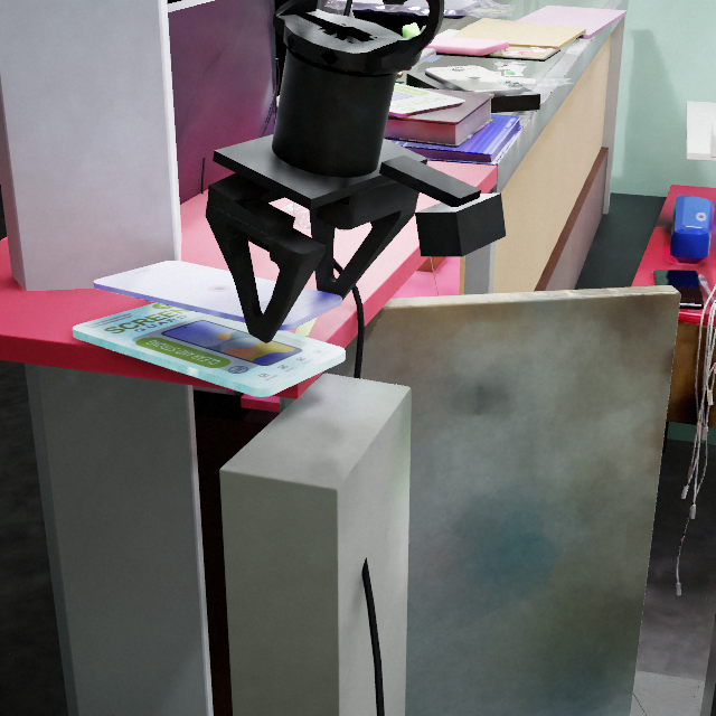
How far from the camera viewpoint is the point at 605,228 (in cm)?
246.7

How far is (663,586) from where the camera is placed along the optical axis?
233.8 cm

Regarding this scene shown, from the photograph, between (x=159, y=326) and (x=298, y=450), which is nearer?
(x=298, y=450)

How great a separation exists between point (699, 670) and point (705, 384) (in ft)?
1.75

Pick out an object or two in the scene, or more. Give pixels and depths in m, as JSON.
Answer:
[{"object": "blue container", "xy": [693, 242], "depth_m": 2.137}, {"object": "pale lavender package", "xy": [187, 283], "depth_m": 0.711}, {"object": "black cord", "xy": [378, 698], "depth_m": 0.619}]

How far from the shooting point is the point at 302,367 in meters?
0.66

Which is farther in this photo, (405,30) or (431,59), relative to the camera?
(405,30)

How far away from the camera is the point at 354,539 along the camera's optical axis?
638mm

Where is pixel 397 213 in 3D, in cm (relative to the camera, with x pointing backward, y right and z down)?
(-64.8, 2.2, -8.0)

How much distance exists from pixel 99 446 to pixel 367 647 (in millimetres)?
265

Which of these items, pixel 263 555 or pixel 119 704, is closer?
pixel 263 555

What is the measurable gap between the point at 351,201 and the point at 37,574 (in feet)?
6.43

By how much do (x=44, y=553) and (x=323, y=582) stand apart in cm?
195.3

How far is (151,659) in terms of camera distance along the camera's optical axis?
3.027 ft

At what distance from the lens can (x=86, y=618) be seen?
35.44 inches

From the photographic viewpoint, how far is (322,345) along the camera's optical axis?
692mm

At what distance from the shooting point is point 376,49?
0.56 metres

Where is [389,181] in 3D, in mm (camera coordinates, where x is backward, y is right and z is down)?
(-624, 17, -94)
